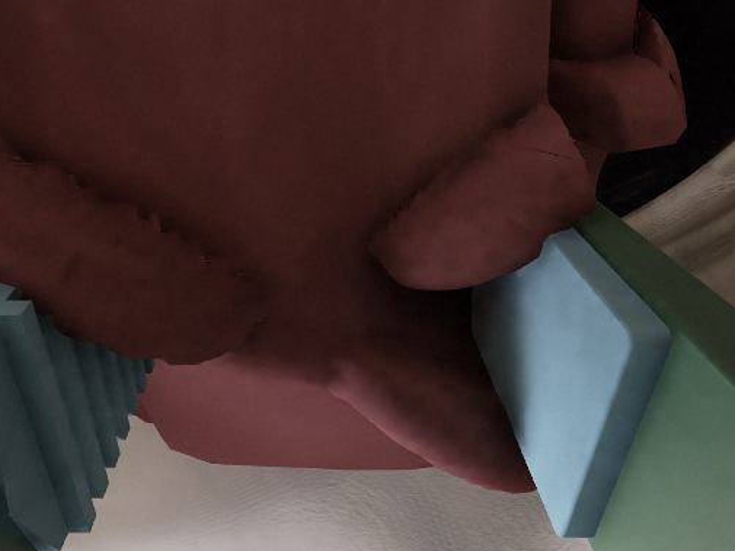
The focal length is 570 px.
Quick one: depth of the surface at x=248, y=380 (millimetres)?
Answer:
I'd say 73 millimetres.
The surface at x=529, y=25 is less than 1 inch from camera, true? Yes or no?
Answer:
no
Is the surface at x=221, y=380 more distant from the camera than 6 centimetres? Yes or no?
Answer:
yes
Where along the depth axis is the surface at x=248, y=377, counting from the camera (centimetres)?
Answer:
7 centimetres or so.
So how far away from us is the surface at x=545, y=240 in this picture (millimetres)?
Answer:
Somewhere near 57 millimetres.
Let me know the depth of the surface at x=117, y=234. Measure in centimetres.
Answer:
About 5 centimetres.
